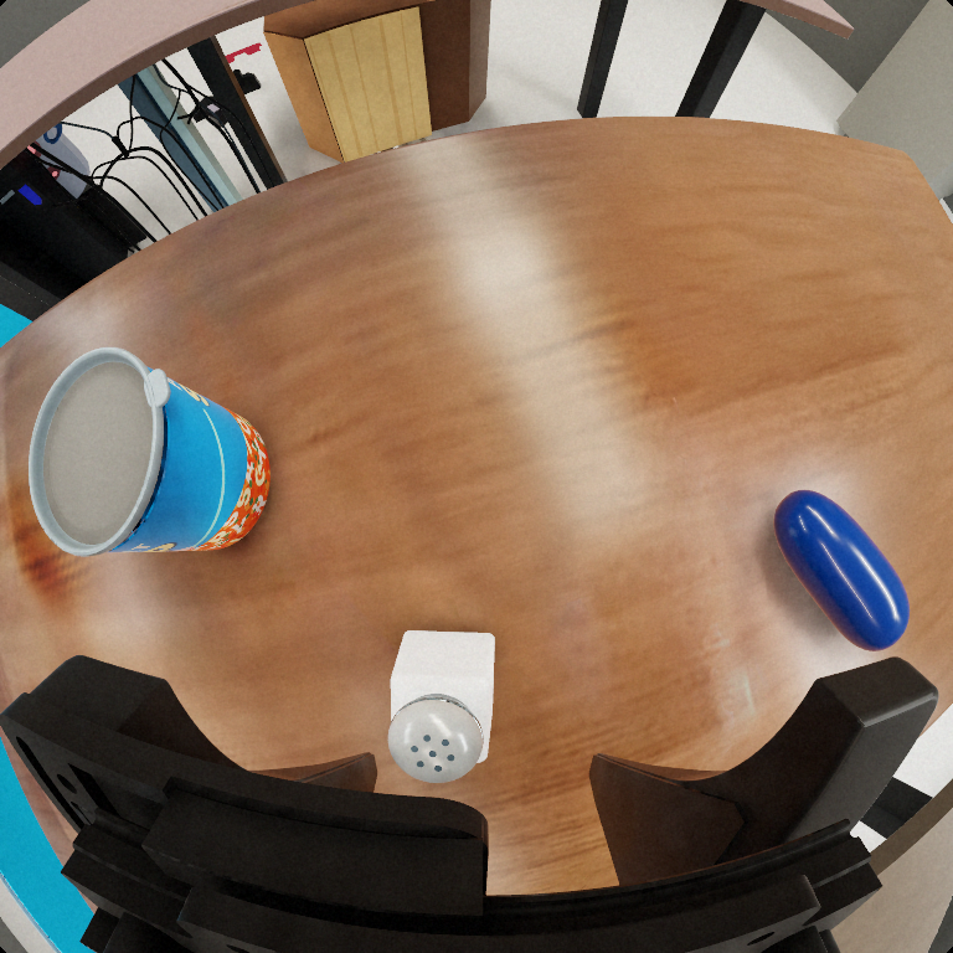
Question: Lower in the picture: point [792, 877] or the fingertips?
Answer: point [792, 877]

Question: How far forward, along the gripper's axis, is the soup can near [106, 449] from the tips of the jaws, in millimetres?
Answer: roughly 6 mm

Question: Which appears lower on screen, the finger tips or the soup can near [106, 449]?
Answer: the finger tips

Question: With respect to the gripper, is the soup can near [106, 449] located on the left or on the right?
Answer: left

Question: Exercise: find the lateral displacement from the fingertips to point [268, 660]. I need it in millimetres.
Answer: 96 mm left

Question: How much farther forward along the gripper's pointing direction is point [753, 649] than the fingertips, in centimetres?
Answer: roughly 5.1 cm

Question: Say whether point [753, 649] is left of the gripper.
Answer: no

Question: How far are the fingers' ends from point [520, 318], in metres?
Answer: roughly 0.183 m

